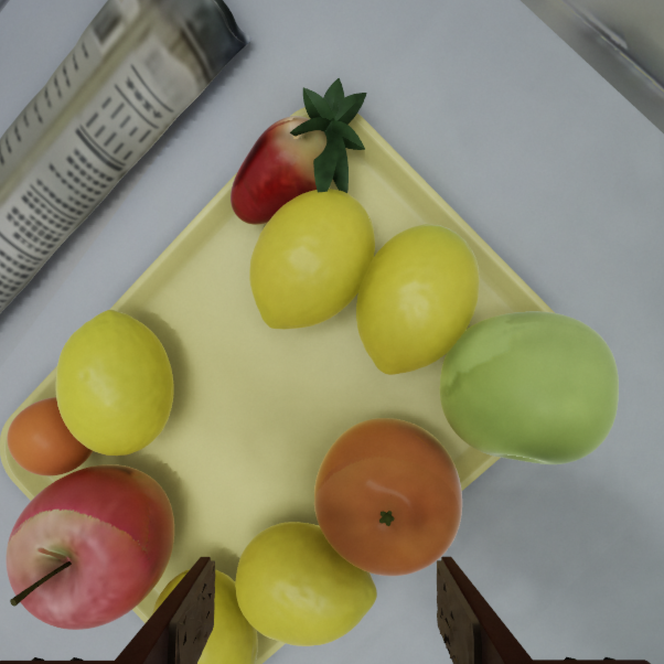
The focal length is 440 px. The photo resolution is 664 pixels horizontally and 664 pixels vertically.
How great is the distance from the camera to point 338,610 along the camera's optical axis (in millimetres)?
216

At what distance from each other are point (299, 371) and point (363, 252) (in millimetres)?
89

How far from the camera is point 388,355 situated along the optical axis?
214mm

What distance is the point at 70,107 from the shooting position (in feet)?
0.804

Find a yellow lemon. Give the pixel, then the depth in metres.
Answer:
(437,267), 0.200 metres

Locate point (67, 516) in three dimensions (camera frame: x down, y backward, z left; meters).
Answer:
(0.092, -0.217, 0.131)

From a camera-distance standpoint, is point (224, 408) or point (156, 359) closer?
point (156, 359)

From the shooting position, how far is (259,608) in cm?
22.0

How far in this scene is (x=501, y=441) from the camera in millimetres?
190

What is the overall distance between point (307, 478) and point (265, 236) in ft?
0.486

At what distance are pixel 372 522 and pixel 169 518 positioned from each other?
125 millimetres

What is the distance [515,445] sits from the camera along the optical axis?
0.187 m

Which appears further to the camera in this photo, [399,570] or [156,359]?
[156,359]

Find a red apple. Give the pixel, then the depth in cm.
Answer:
(107, 532), 21.8 cm

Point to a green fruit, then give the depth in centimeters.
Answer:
[541,413], 17.8 centimeters

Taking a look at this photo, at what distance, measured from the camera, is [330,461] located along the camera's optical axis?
22.0 cm

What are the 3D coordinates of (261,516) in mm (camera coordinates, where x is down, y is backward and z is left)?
(116, -275, 44)

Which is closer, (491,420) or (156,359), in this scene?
(491,420)

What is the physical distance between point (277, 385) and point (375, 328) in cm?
8.7

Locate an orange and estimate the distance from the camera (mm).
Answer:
[366,509], 202 mm

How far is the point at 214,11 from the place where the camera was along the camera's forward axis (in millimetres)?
242
